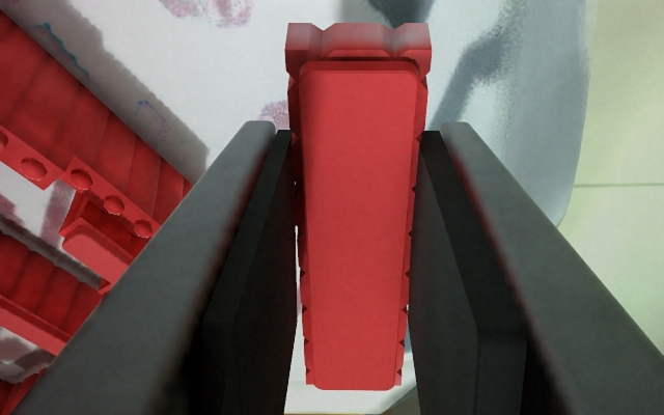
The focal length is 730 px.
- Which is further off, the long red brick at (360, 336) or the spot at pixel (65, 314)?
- My answer is the spot at pixel (65, 314).
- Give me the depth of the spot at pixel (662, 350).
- Approximately 1502 mm.
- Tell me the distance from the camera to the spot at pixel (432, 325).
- Close to 72 mm.
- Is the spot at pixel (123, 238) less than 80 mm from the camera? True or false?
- false
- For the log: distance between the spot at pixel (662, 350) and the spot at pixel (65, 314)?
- Around 1537 mm.
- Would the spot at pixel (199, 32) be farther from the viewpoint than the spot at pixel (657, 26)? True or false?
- false
